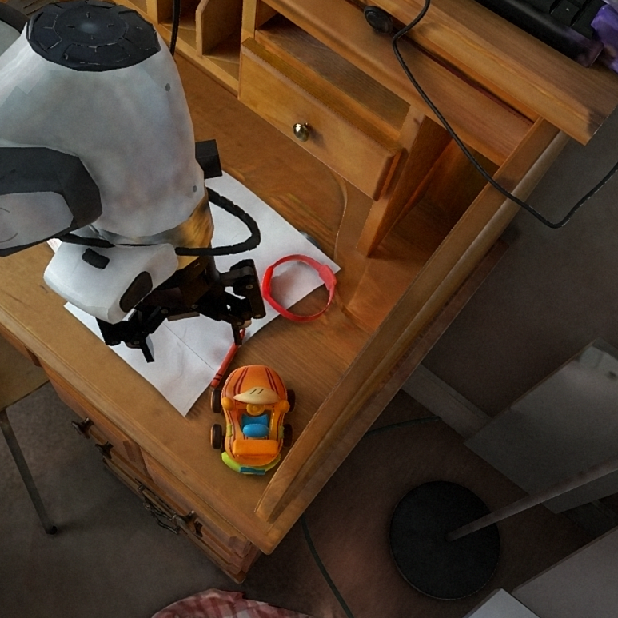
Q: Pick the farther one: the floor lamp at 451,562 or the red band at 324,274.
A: the floor lamp
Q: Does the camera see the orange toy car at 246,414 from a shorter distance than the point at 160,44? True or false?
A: false
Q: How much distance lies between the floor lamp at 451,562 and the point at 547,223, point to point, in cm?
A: about 111.9cm
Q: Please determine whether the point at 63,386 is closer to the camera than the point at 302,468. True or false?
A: false
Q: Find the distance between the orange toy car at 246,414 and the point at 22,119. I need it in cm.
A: about 46.3cm
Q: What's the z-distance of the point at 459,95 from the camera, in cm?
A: about 56.1cm
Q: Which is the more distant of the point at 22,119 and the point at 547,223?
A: the point at 547,223
